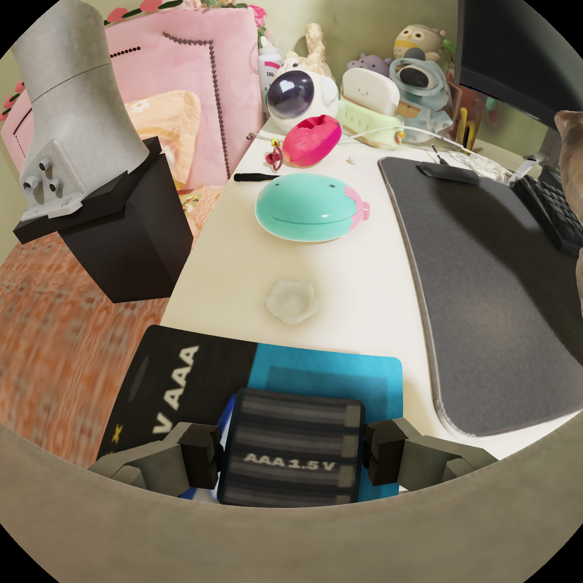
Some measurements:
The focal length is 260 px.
How far in front of the end effector tip, along its axis, is the dark grey desk mat seen at (498, 248), in cm?
9.0 cm

Lateral offset, tool tip to the dark grey desk mat seen at (498, 248), in cm?
right by 18.7 cm

how far ahead of the gripper tips is the small flower shaped dish seen at (303, 301) along its axis
(in cm)
6.3 cm

which way to nudge the arm for the teal egg-shaped shell seen at (327, 200), left or right
right

Please give the three-axis offset from the jaws to the pink-red oval shell seen at (296, 145). (in cm)
right by 0.7 cm, then up by 20.5 cm, then forward by 14.3 cm

